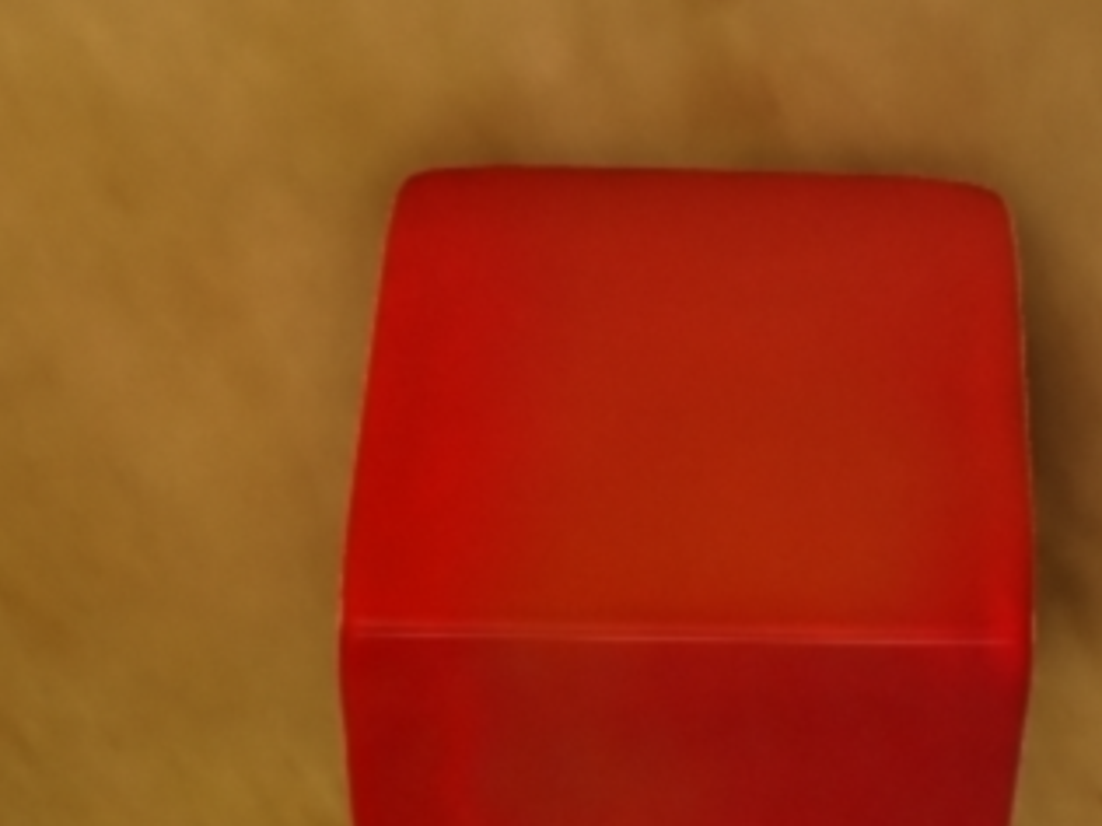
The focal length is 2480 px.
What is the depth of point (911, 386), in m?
0.15
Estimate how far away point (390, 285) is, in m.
0.15
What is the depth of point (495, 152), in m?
0.16
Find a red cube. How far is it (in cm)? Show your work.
Pixel: (631, 512)
Edges: (346, 524), (1035, 543)
Apparent size = sqrt((1035 - 346)^2 + (543 - 524)^2) = 689 px
True size: about 3.9 cm
Depth = focal length * true size / apparent size = 2480 * 3.9 / 689 = 14.0 cm
